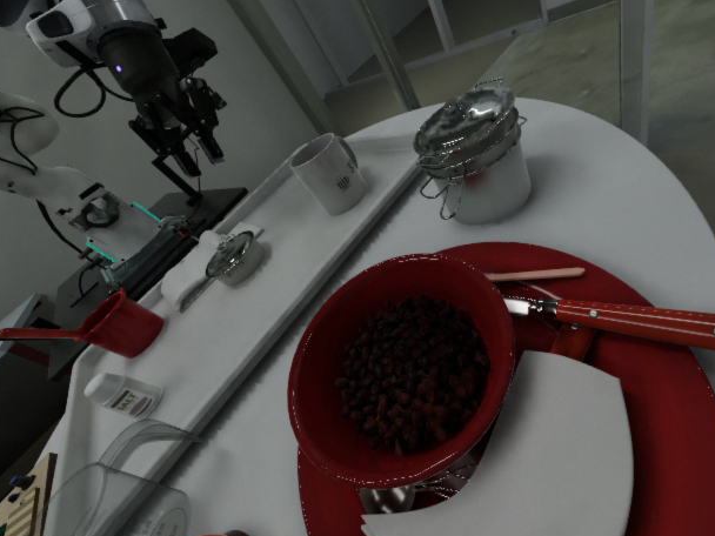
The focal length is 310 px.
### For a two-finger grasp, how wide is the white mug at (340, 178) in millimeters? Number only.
124

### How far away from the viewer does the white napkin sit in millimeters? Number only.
153

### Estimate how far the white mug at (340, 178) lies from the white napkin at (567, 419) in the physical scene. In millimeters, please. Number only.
391

